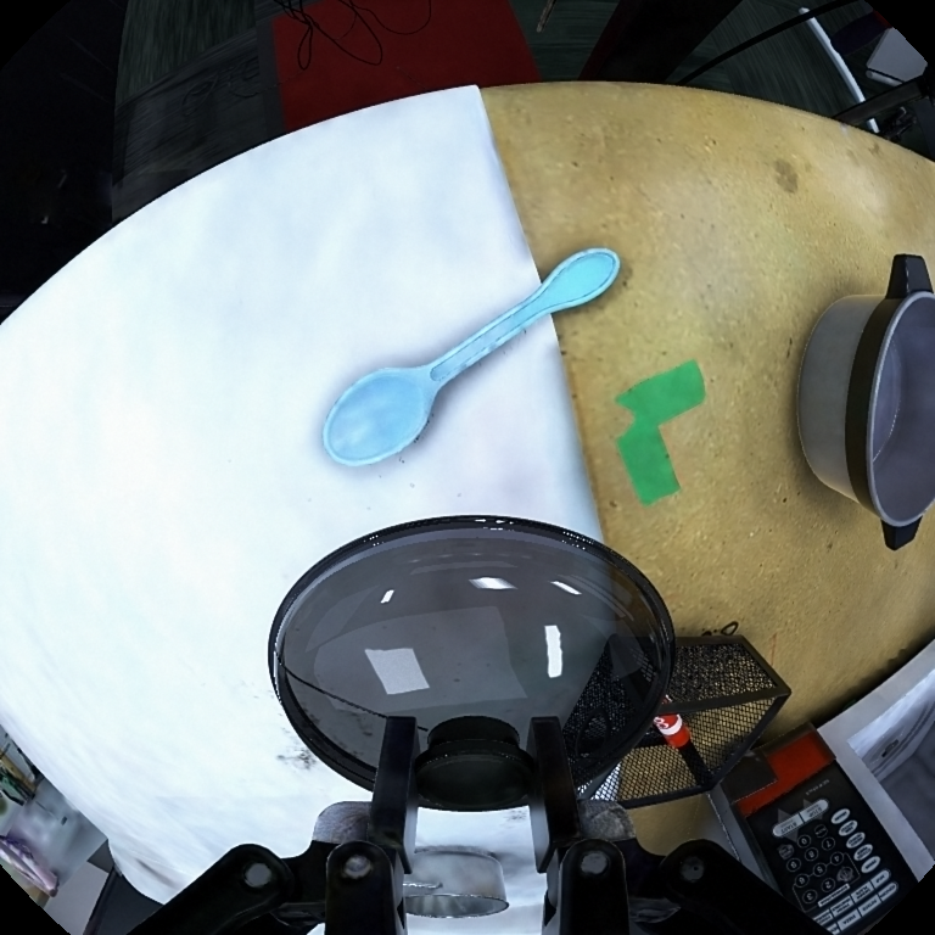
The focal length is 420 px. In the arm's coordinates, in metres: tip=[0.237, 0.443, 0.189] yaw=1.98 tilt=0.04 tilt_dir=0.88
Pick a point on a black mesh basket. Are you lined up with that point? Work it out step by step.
Black mesh basket: pixel (709, 703)
Spot straight below the gripper: (466, 552)
Offset right in the picture ≈ 0.118 m
Offset up in the picture ≈ -0.062 m
Picture right, in the arm's axes = (cos(yaw), sin(yaw)) = (cos(1.98), sin(1.98)) = (-0.398, 0.917)
Picture up, in the arm's axes = (-sin(yaw), cos(yaw)) = (-0.917, -0.398)
Move = offset right × picture right + offset up × picture up = 0.118 × (-0.398, 0.917) + (-0.062) × (-0.917, -0.398) = (0.010, 0.133) m
Goal = tip + move = (0.237, 0.443) + (0.010, 0.133) = (0.247, 0.576) m
Length of the move = √(0.010² + 0.133²) = 0.133 m
Lined up (within 0.02 m)? 0.133 ≥ 0.02, so no
